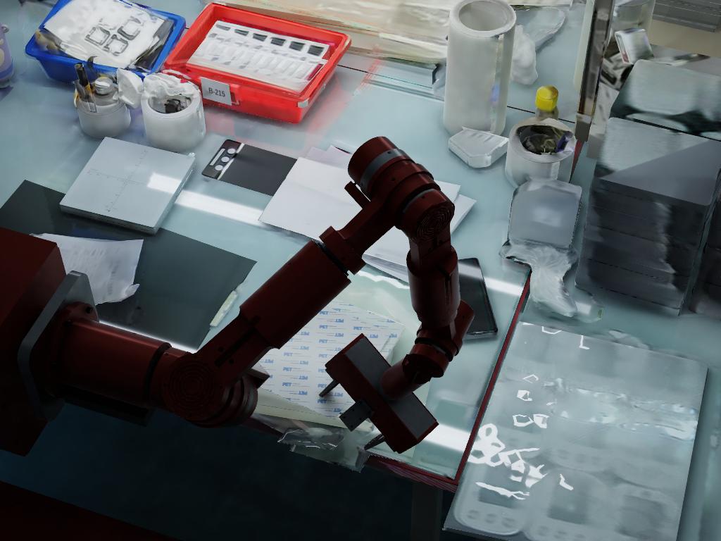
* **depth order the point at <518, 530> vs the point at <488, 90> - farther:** the point at <488, 90>
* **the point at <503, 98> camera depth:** 2.30 meters
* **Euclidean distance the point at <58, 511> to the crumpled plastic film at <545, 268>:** 1.03 meters
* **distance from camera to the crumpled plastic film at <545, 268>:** 2.13 meters
